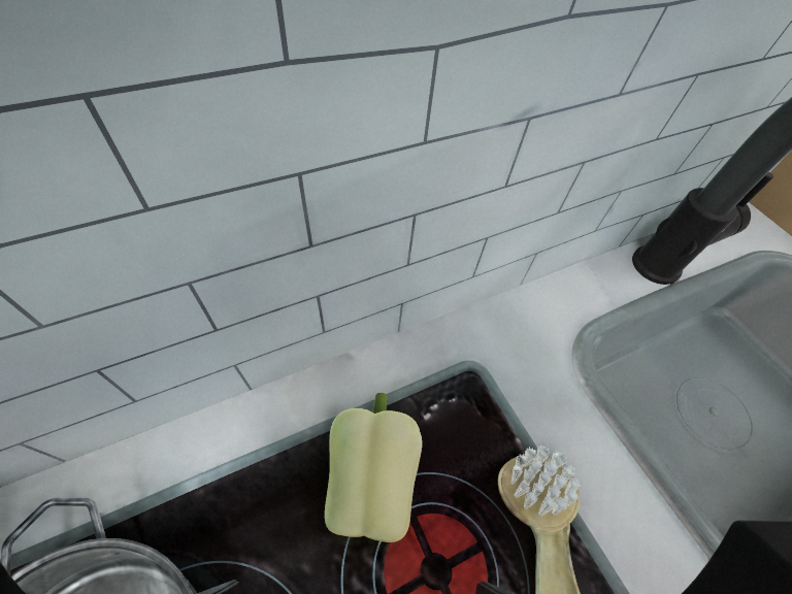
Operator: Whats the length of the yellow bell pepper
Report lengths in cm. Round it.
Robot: 7 centimeters.
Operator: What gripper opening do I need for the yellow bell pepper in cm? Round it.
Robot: 4 centimeters.
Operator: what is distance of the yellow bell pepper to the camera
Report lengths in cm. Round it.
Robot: 19 centimeters.
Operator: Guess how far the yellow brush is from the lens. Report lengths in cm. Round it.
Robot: 21 centimeters.
